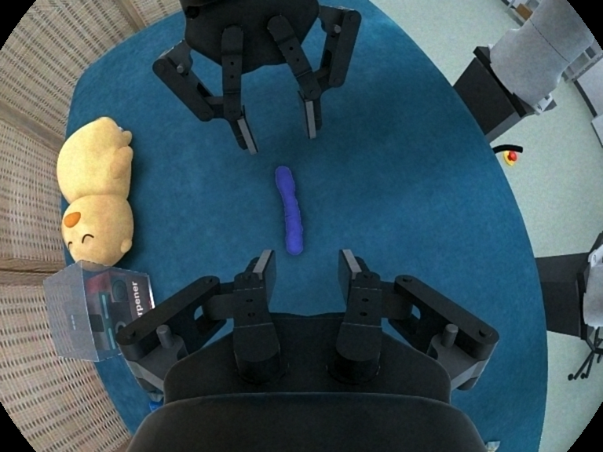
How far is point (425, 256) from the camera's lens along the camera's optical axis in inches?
10.04

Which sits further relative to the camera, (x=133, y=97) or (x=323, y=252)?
(x=133, y=97)

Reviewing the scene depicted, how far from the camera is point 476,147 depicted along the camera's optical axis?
277mm

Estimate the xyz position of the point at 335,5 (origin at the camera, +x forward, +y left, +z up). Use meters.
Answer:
(0.331, -0.068, 0.439)

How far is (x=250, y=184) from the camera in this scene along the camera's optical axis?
0.889 ft

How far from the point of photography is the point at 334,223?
26.2 centimetres

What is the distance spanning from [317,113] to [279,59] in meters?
0.056

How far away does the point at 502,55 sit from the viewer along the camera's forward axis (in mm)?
259

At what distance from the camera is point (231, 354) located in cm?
6.2

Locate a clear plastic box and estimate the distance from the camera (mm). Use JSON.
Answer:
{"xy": [89, 301], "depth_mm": 148}

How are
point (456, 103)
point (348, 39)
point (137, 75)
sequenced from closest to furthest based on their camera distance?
1. point (348, 39)
2. point (456, 103)
3. point (137, 75)

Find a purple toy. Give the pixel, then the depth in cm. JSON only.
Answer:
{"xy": [286, 177], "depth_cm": 25.4}

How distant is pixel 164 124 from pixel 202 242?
18.9cm

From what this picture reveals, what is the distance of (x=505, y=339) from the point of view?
0.232 m

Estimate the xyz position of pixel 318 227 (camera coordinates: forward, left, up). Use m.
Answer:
(0.262, -0.018, -0.002)

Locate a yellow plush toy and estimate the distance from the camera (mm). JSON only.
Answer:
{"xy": [105, 238], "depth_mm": 202}

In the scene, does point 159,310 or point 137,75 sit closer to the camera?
point 159,310

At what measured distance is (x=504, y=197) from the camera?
0.265 metres

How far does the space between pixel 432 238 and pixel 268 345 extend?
26.1 centimetres

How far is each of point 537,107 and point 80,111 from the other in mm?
934
